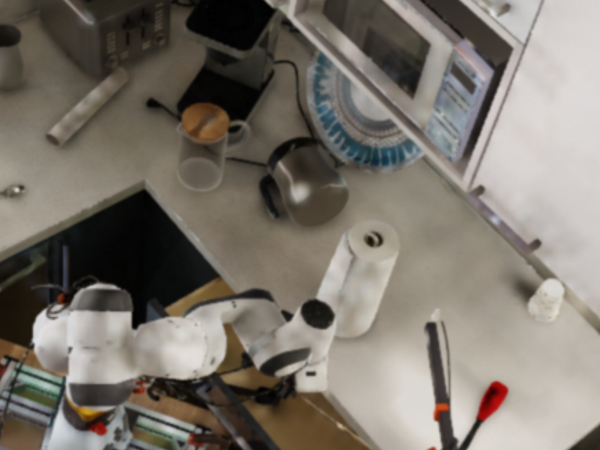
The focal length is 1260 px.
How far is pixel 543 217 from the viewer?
2.39 m

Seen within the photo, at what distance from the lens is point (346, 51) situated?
2661mm

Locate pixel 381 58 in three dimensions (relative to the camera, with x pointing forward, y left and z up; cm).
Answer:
(257.6, -16.6, 34.2)

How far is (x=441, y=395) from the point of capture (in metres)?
2.31

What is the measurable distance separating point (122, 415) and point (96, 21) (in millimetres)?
985

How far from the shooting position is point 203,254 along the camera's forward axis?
3003mm

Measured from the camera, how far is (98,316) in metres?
2.19

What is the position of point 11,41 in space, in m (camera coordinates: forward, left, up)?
(3.137, 0.715, 0.455)

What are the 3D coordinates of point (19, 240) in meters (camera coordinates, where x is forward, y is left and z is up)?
(2.920, 0.642, -0.036)

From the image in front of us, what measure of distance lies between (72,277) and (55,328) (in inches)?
37.82

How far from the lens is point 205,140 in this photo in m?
2.91

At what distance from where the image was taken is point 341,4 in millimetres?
2600

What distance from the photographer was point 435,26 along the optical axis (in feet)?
7.86

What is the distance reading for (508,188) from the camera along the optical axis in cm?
243.5
